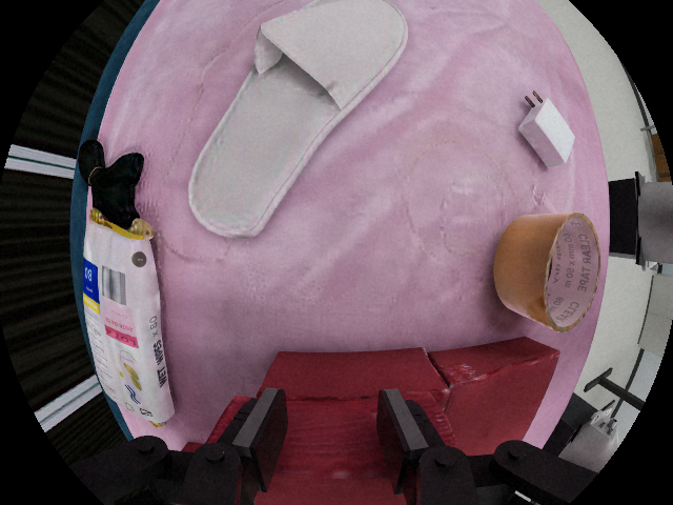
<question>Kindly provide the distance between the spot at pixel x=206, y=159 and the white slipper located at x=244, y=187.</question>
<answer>around 43 mm</answer>
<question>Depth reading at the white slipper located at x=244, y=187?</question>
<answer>around 154 mm</answer>
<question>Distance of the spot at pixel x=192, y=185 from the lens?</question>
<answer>around 153 mm</answer>
